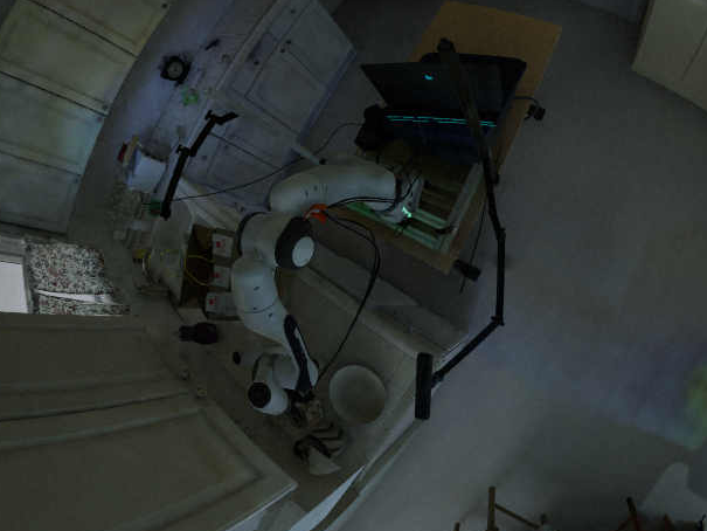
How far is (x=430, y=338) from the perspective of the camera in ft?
4.144

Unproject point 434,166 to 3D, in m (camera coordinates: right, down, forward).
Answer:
(0.307, -0.382, 1.237)

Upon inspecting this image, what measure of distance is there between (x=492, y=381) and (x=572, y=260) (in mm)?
835

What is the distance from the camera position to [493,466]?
1.675 meters

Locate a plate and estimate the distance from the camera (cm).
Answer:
(353,395), 112.1 cm

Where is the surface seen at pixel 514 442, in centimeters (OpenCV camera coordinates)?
(92.6, 105.7, 164.1)

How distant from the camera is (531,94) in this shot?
1073mm

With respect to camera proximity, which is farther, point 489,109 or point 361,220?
point 361,220

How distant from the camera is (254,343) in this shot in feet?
4.457

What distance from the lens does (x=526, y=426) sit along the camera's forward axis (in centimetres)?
162.4

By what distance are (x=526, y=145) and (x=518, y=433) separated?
1.738 m

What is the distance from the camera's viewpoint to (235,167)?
217.5cm

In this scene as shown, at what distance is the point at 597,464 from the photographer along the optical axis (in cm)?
137.8

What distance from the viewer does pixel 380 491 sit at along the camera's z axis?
197.7 centimetres

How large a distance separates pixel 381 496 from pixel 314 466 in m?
1.384

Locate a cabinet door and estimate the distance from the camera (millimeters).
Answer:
[127, 370], 689 millimeters

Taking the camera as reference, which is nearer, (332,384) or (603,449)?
(332,384)

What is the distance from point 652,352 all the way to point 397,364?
1560 mm

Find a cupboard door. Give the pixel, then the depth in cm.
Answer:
(33,194), 131.7 cm

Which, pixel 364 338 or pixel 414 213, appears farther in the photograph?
pixel 414 213
